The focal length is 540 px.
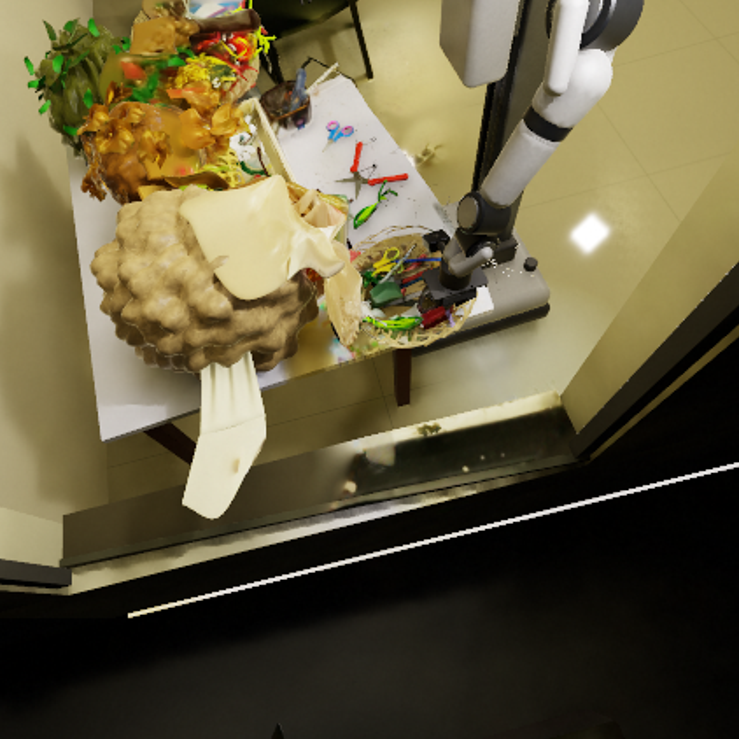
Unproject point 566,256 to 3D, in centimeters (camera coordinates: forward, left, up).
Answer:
(202.6, -70.0, 41.4)

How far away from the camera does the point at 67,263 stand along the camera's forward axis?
184.3 cm

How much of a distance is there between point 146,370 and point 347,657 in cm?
104.9

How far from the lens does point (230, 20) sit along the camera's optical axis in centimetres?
126.8

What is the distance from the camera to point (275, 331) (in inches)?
40.18

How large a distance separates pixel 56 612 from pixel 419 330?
107.4cm

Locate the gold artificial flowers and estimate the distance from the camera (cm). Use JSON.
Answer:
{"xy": [116, 161], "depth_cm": 109.8}

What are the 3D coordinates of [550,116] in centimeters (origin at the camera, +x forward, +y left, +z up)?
(69.5, -22.5, 32.0)

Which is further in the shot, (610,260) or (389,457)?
(610,260)

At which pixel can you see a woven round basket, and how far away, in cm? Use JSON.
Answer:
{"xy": [373, 253], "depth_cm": 120.6}

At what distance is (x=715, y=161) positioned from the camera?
7.072 ft

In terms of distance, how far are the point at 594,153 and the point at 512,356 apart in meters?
0.97

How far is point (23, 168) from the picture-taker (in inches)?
66.06

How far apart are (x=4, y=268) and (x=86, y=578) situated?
920mm

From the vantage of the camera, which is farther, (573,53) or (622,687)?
(622,687)

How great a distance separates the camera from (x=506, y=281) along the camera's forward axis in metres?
1.78

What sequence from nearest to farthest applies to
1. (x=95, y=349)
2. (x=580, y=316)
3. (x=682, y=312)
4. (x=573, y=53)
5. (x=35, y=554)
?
(x=573, y=53)
(x=682, y=312)
(x=35, y=554)
(x=95, y=349)
(x=580, y=316)

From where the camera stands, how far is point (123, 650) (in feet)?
5.46

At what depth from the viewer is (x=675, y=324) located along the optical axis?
728mm
